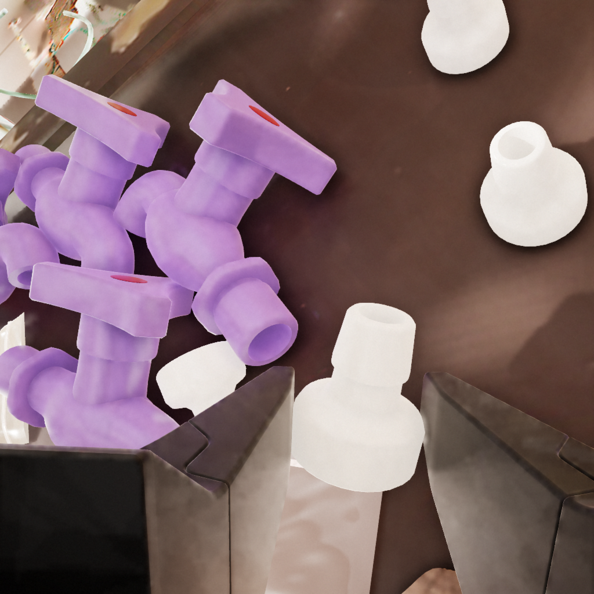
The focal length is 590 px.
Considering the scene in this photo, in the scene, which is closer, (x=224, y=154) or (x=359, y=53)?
(x=224, y=154)

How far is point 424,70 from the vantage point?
18.6 centimetres

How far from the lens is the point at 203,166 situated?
0.560 ft

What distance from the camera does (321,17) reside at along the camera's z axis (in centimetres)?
21.8

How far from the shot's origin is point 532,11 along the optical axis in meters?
0.175

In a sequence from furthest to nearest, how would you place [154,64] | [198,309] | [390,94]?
[154,64], [390,94], [198,309]

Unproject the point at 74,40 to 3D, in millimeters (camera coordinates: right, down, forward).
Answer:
(-211, -243, 556)

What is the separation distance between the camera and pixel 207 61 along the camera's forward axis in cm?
24.2

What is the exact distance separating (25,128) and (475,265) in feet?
0.755

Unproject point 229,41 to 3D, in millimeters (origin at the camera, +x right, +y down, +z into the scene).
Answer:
(-28, -105, 240)

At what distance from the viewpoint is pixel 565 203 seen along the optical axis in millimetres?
138

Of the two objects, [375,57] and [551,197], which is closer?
[551,197]

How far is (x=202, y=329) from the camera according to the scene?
19.2 cm

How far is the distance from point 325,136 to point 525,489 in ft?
0.495

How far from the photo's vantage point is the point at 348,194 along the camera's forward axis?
0.183 meters

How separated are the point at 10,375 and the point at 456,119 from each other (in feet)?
0.535

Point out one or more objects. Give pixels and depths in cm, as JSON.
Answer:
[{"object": "white nozzle", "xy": [538, 213], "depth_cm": 14.0}, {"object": "purple tap", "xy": [204, 260], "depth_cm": 16.9}]

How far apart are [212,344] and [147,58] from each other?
0.164m
